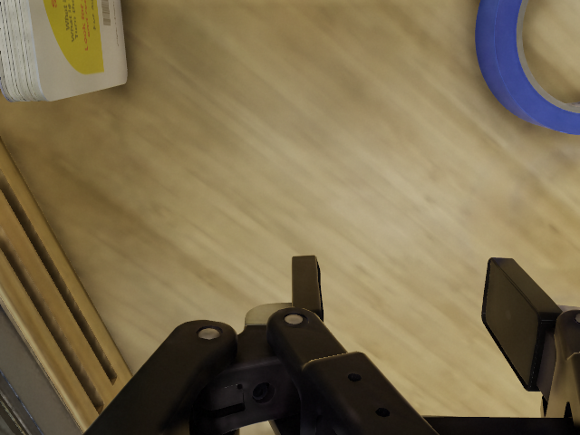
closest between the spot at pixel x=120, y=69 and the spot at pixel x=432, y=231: the spot at pixel x=120, y=69
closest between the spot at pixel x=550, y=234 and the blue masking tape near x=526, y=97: the blue masking tape near x=526, y=97
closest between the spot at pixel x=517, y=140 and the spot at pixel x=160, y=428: the spot at pixel x=160, y=428
